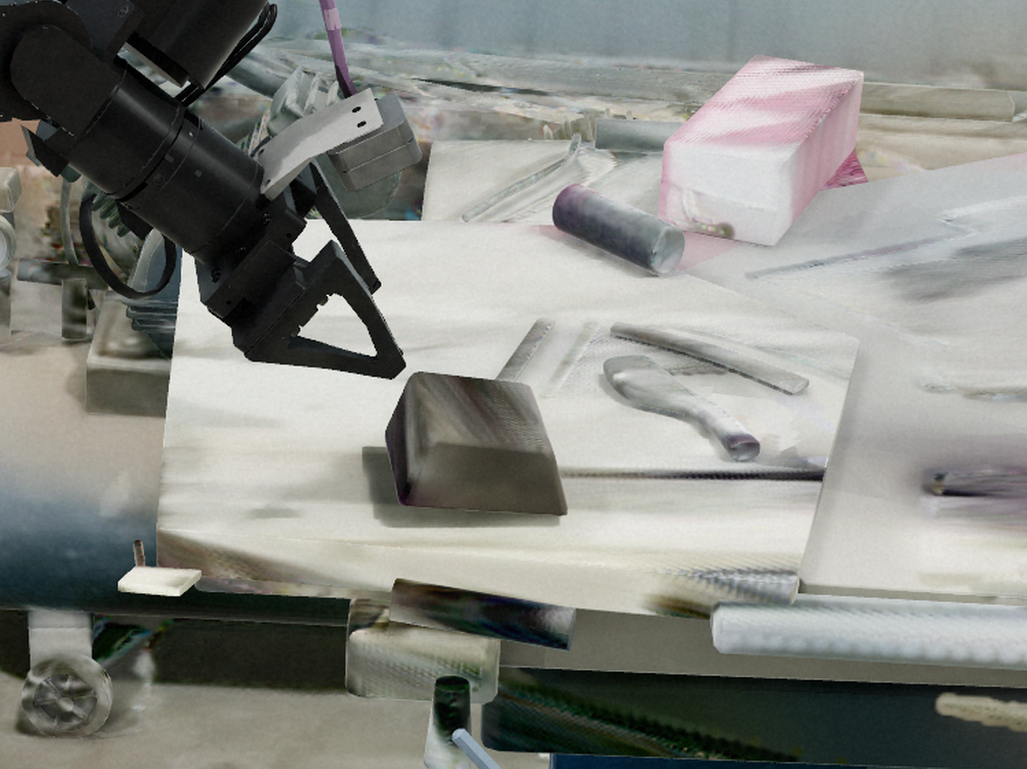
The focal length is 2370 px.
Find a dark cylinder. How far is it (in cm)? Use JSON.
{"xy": [616, 225], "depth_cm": 152.6}
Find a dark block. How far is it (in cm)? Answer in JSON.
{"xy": [443, 448], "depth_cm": 120.5}
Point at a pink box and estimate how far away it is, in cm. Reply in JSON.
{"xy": [765, 128], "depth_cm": 162.7}
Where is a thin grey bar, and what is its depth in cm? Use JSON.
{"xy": [745, 363], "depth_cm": 139.8}
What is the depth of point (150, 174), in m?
1.138
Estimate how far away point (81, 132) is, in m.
1.098
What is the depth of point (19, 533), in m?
2.432
